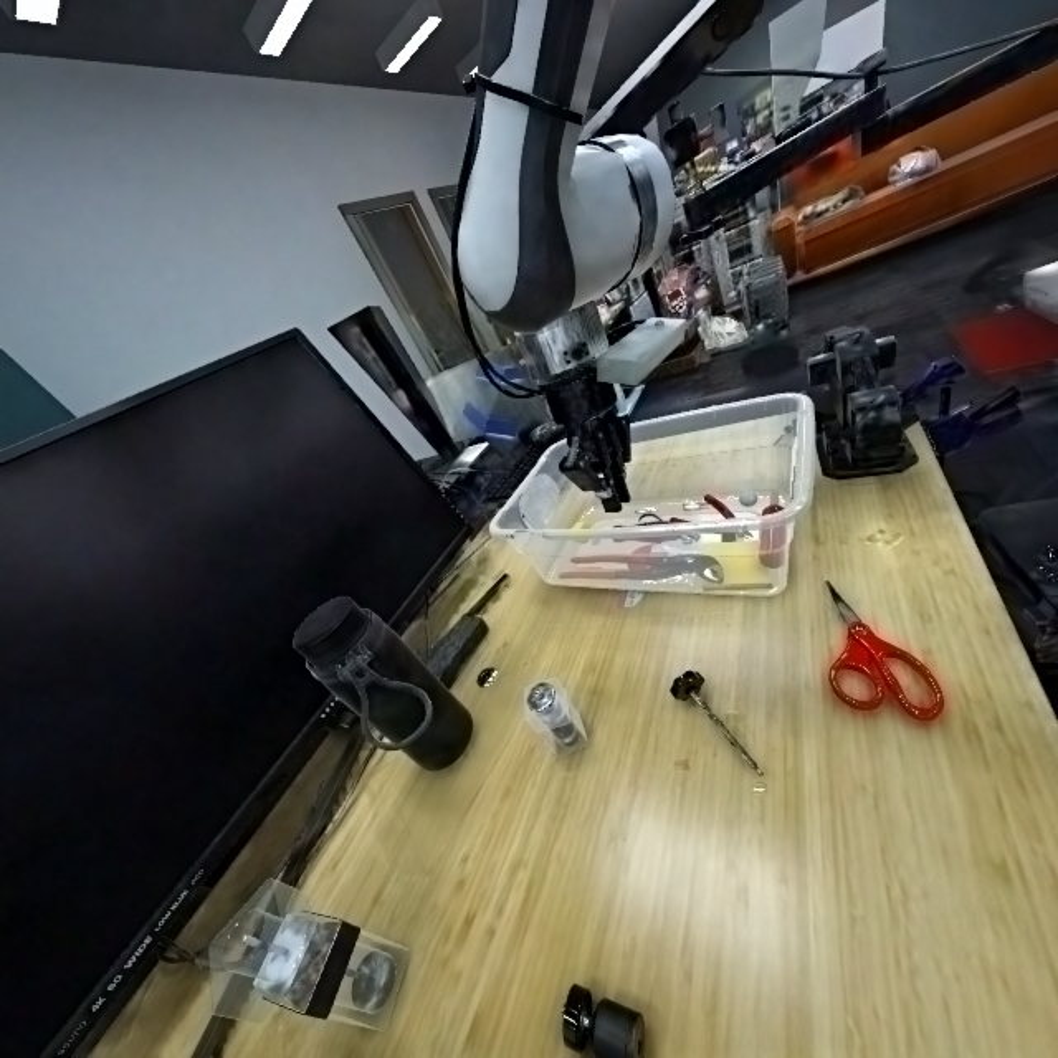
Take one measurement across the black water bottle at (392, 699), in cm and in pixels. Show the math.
Actual span ≈ 9.7 cm
Opposite edges: (362, 728), (428, 666)
Span in the image = √((428 − 362)² + (728 − 666)²) = 91 px
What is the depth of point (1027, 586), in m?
0.390
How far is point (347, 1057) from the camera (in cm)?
31.2
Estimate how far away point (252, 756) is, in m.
0.459
